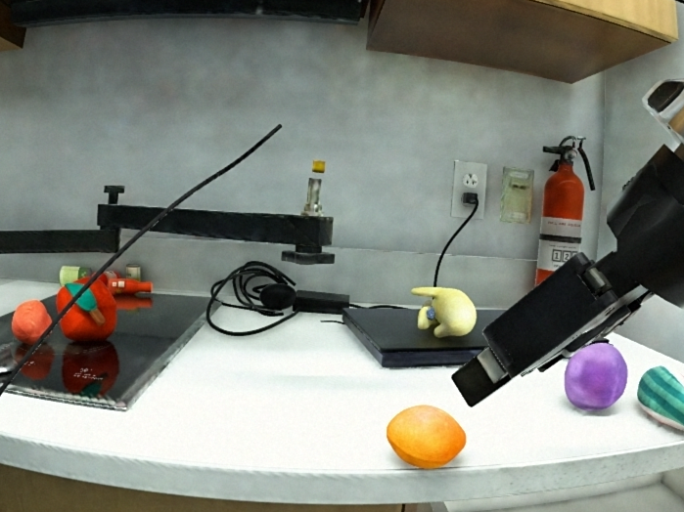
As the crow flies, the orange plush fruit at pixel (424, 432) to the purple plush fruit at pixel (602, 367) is 8.2 inches.
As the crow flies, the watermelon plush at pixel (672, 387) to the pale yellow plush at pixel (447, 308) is 11.4 inches.
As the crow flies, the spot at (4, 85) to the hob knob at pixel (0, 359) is 30.0 inches.
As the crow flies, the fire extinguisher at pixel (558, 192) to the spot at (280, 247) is 21.2 inches.
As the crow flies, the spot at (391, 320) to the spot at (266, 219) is 13.7 inches.
